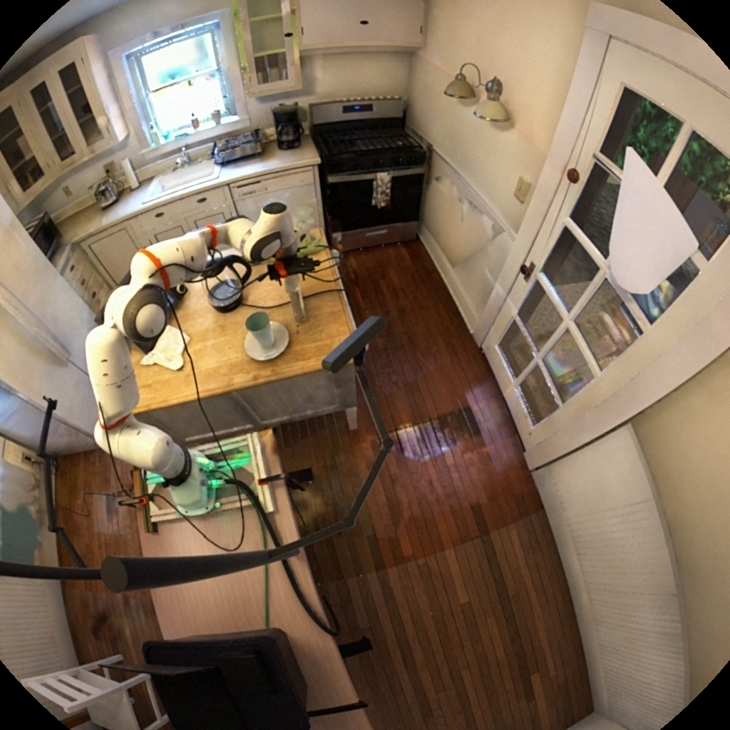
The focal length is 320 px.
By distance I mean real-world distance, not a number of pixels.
straight-line distance the point at (356, 311) to the point at (331, 130) = 1.57 metres
camera proximity the dish rack seen at (253, 147) vs the point at (76, 415) = the point at (76, 415)
Distance (the dish rack seen at (253, 147), the point at (417, 396)) = 2.14 metres
real distance the point at (336, 13) to the light green cup seen at (261, 321) = 2.12 metres
which farther the point at (574, 199) or the coffee maker seen at (280, 115) = the coffee maker seen at (280, 115)
farther of the point at (356, 311) and the light green cup seen at (261, 321) = the point at (356, 311)
closest to lens, the point at (417, 396) or the point at (249, 708) = the point at (249, 708)
